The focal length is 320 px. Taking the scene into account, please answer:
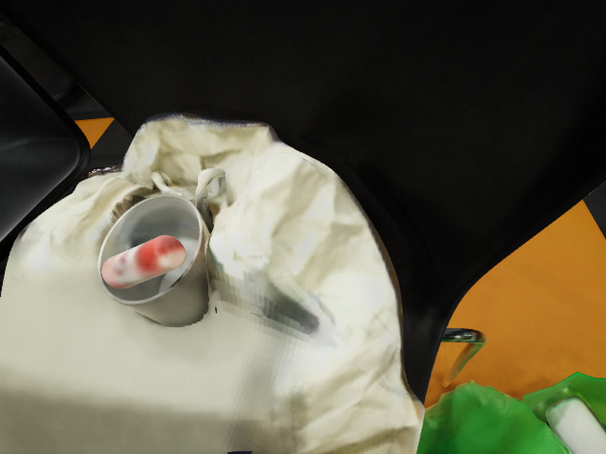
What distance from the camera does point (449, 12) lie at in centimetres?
13.6

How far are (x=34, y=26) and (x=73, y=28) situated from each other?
3.7 centimetres

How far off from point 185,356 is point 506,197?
25.8cm

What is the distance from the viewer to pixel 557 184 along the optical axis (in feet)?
0.444

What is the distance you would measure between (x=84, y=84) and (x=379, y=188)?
1.092 feet

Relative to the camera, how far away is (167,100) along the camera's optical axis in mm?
320

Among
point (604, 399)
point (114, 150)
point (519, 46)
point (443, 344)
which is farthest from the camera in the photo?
point (114, 150)

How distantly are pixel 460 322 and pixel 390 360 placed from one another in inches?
24.98

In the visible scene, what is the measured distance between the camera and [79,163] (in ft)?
1.776

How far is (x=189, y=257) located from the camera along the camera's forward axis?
344mm

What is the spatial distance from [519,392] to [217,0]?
817 millimetres

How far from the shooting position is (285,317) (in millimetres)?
219

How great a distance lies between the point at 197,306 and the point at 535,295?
2.648 feet

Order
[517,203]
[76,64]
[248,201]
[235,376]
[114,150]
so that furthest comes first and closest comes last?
[114,150]
[76,64]
[235,376]
[248,201]
[517,203]

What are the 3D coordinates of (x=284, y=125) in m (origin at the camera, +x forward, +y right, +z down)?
(0.259, -0.015, -0.083)

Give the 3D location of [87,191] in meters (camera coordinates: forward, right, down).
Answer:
(0.317, -0.215, -0.036)

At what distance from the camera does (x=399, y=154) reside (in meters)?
0.204

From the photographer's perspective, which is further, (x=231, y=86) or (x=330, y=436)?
(x=231, y=86)

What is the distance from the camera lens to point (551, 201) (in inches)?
5.61

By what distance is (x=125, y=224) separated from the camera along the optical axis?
288 millimetres

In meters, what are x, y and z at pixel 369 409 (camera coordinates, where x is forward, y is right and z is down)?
(0.208, 0.044, 0.119)

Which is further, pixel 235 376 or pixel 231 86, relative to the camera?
pixel 231 86

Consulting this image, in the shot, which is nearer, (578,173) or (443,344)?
(578,173)
